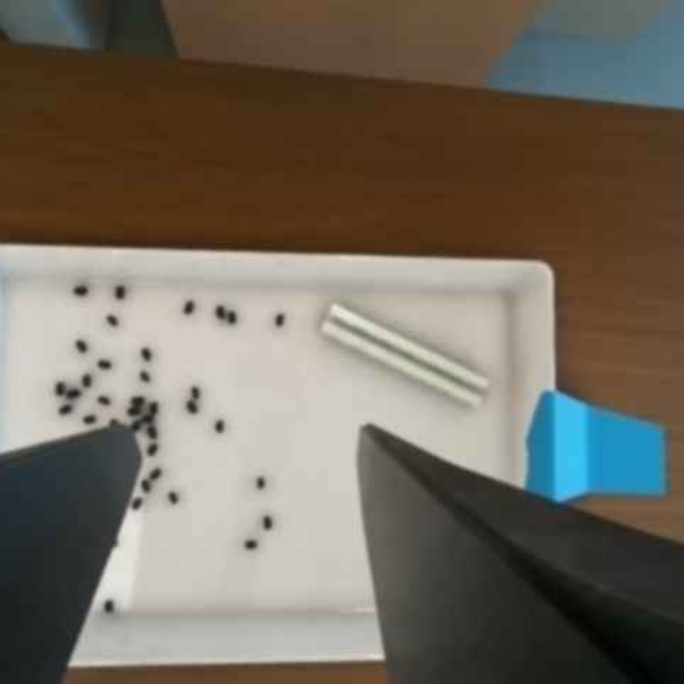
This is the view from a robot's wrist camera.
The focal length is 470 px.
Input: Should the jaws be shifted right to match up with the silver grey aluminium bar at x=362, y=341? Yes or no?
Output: Yes
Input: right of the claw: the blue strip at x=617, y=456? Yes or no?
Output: Yes
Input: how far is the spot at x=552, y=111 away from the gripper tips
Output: Around 0.389m to the spot at x=552, y=111.
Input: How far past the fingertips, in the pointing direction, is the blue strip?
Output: Roughly 0.153m.
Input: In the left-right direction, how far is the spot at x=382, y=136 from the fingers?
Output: Just about 0.070m right.
